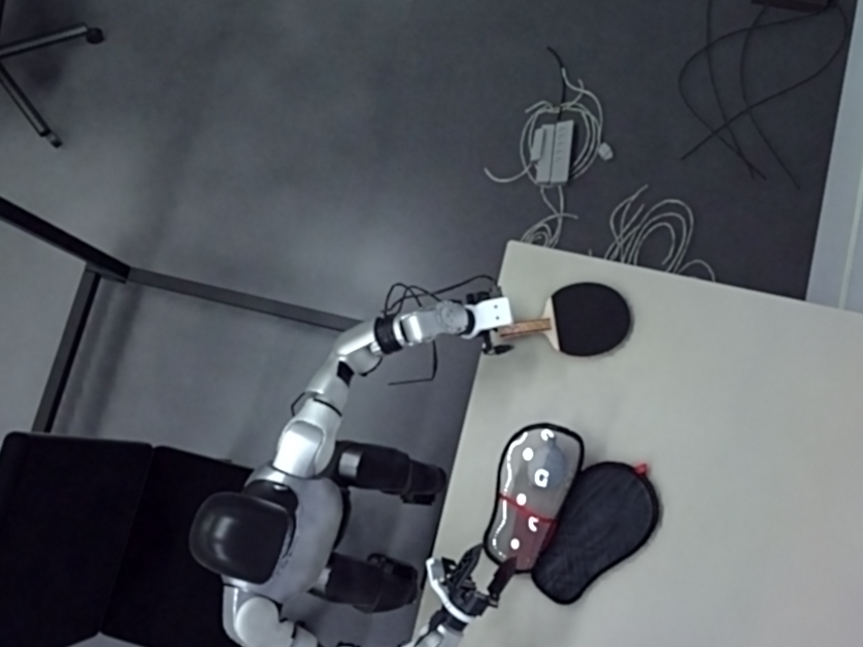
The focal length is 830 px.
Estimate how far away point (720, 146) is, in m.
2.452
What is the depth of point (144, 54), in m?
2.672
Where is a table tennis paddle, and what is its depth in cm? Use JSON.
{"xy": [581, 328], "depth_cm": 159.3}
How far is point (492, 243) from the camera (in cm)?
245.3
